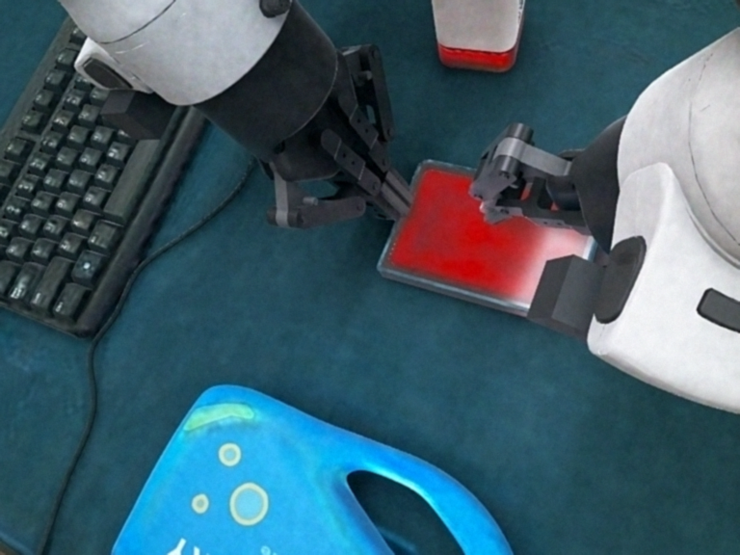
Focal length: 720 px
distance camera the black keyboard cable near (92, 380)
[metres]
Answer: 0.491 m
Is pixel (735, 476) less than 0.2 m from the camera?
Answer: No
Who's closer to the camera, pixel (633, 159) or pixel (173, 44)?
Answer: Pixel (633, 159)
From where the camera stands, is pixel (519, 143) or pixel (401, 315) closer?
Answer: Pixel (519, 143)
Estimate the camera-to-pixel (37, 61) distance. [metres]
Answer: 0.601 m
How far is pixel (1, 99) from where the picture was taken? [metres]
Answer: 0.594 m
